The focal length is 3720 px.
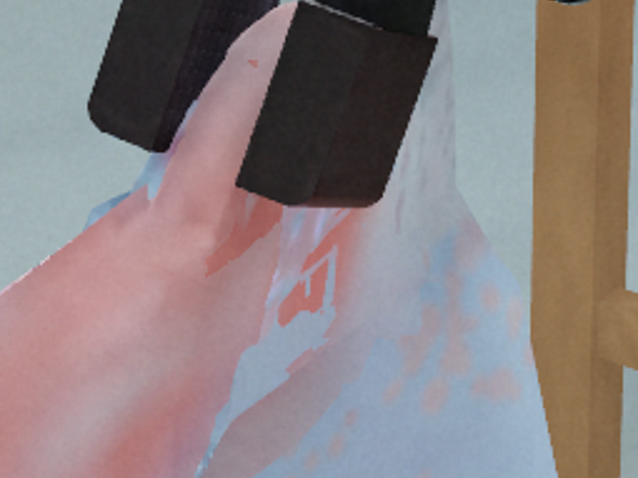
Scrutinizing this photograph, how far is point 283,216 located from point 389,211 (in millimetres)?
35

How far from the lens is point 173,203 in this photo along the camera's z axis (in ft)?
1.125

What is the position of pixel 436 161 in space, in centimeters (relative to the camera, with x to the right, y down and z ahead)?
(1.3, -0.8, 40.3)

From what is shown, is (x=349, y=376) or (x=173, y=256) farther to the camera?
(x=349, y=376)

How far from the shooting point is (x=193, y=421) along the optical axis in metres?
0.359

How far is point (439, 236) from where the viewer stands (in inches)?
15.94

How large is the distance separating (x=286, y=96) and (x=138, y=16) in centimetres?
1.6

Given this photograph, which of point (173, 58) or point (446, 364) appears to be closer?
point (173, 58)

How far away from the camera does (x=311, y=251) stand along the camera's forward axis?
1.209 feet

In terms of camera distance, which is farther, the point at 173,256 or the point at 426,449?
the point at 426,449

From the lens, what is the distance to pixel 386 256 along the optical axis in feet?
1.288

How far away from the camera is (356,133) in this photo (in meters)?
0.340

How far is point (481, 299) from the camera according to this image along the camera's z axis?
40.7 centimetres

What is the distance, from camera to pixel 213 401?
361mm

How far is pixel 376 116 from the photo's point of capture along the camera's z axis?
34.3 cm

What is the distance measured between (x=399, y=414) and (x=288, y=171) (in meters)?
0.067

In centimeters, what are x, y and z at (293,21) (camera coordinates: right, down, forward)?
(-0.2, -2.0, 33.6)

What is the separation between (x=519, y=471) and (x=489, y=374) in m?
0.012

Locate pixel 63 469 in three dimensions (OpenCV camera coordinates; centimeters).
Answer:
(-2.4, 2.1, 34.4)

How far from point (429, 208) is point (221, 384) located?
0.051 metres
